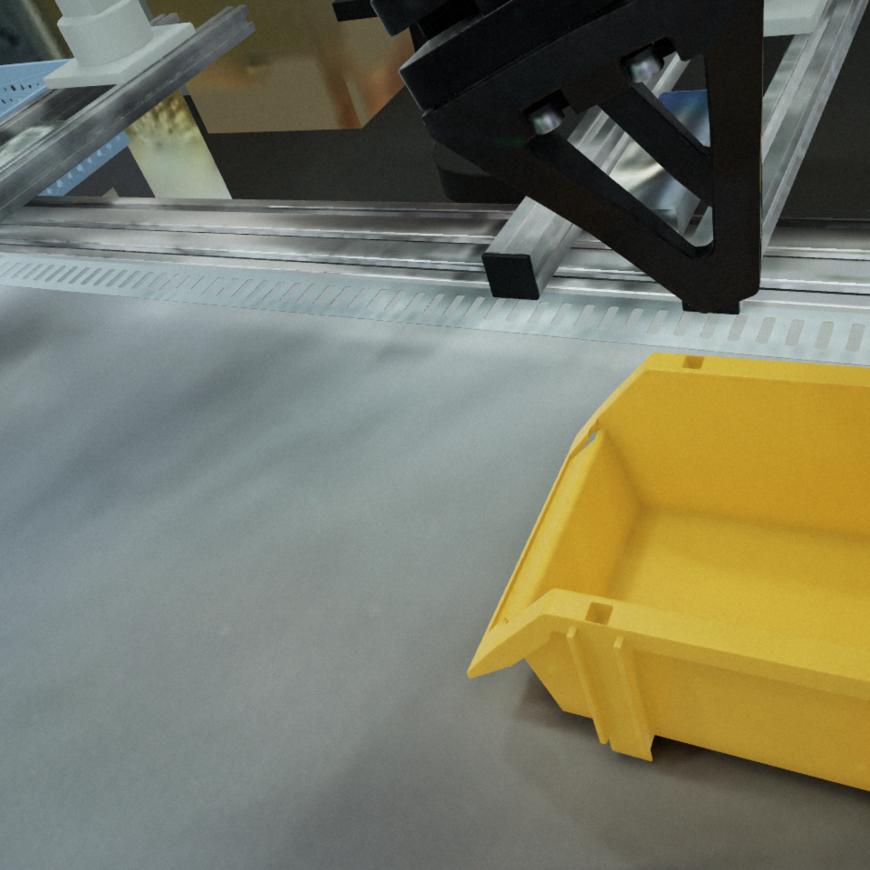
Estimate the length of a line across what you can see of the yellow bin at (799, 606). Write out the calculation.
Actual size ≈ 13.4 cm
Opposite edges: (756, 762), (785, 361)
Size in pixels = sqrt((785 - 756)^2 + (762 - 361)^2) = 402 px
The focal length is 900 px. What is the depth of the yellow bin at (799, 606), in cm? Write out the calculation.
Depth = focal length * actual size / size in pixels = 900 * 13.4 / 402 = 30.0 cm
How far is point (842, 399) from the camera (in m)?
0.306
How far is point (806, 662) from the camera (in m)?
0.234
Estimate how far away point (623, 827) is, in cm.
29.5
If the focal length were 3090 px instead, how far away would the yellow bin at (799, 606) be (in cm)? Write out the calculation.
Depth = focal length * actual size / size in pixels = 3090 * 13.4 / 402 = 103.0 cm
